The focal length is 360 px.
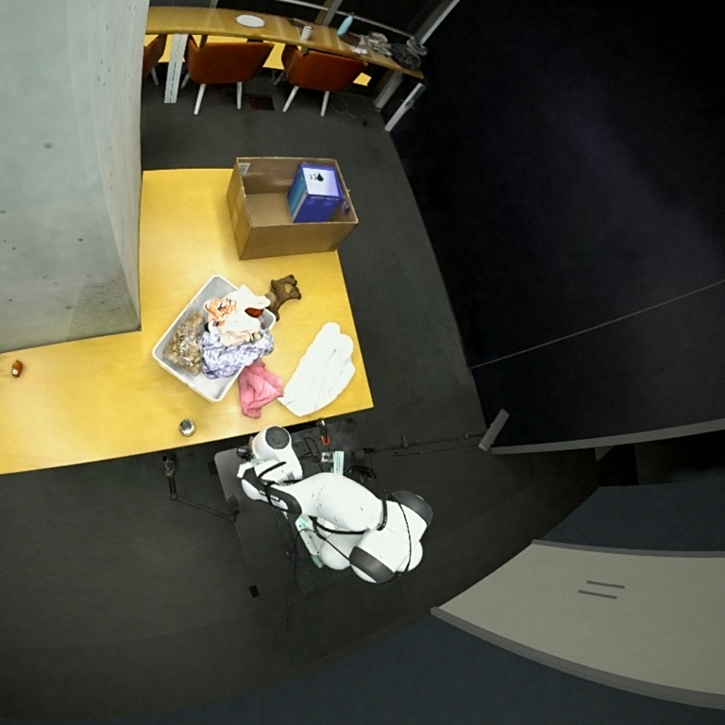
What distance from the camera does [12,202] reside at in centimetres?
38.1

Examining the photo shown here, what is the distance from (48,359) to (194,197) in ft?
3.061

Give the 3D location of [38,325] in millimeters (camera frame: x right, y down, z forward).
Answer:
(-1047, -120, 837)

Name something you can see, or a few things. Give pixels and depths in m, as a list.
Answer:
- brown moose [283,295]: 1.443 m
- white towel [323,366]: 1.495 m
- white storage box [209,391]: 1.274 m
- light peach cloth [240,324]: 1.174 m
- blue box [320,202]: 1.463 m
- brown cardboard box [253,185]: 1.467 m

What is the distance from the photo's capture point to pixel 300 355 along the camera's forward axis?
1.480 metres

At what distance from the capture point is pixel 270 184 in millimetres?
1506

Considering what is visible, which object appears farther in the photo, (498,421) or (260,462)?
(498,421)

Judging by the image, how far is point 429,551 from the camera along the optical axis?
92.79 inches

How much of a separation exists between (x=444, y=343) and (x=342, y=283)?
1411mm

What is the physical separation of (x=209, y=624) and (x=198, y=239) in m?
2.074

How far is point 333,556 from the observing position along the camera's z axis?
91.3cm

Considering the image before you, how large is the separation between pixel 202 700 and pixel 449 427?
104.25 inches

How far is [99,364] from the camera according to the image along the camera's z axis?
43.21 inches

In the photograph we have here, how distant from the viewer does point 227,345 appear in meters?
1.214

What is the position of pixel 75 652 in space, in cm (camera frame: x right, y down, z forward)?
(-168.1, 170.3, 114.5)

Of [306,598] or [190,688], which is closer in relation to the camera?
[306,598]

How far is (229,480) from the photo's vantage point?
1.235 m

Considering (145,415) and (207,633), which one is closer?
(145,415)
